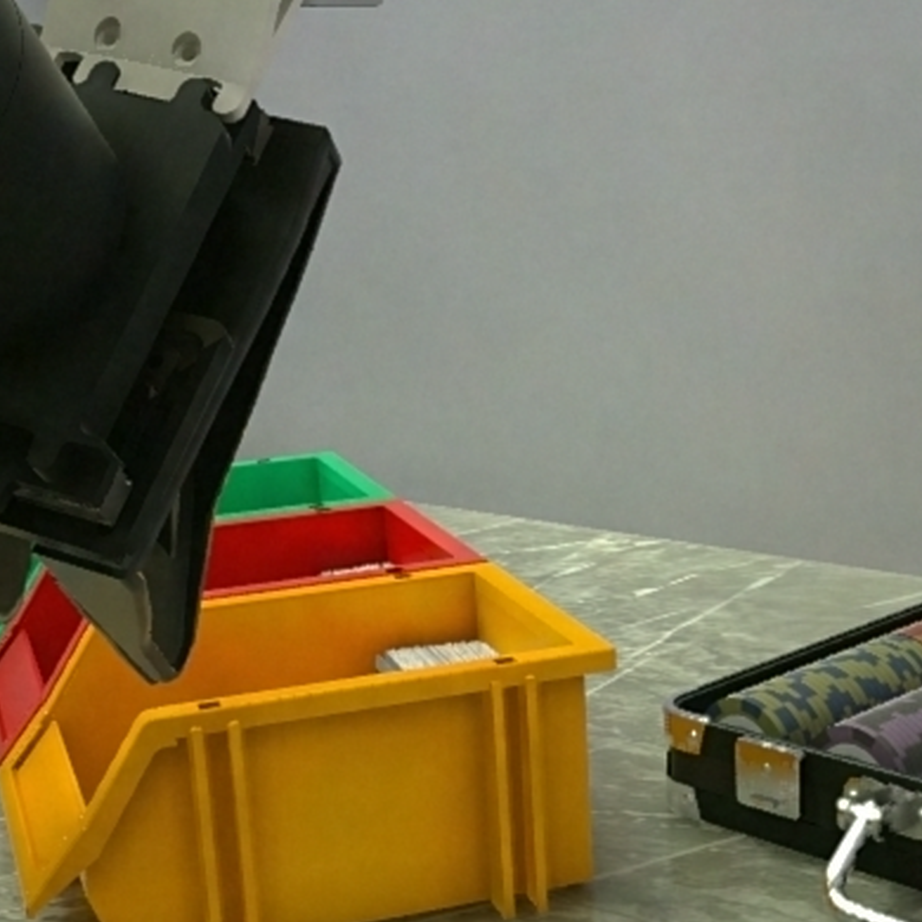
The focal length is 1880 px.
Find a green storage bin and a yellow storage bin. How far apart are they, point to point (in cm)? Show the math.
Green storage bin: pixel (282, 481), depth ≈ 88.6 cm
Yellow storage bin: pixel (492, 786), depth ≈ 56.4 cm
Gap in the image plane ≈ 14.1 cm
Depth gap = 88.6 - 56.4 = 32.2 cm
Straight-line distance = sqrt(gap in the image plane^2 + depth gap^2) = sqrt(14.1^2 + 32.2^2) = 35.2 cm
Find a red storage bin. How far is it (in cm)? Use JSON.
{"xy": [365, 542], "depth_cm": 77.7}
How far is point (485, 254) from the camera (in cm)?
106.8
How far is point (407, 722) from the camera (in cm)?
55.8
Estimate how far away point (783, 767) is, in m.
0.593
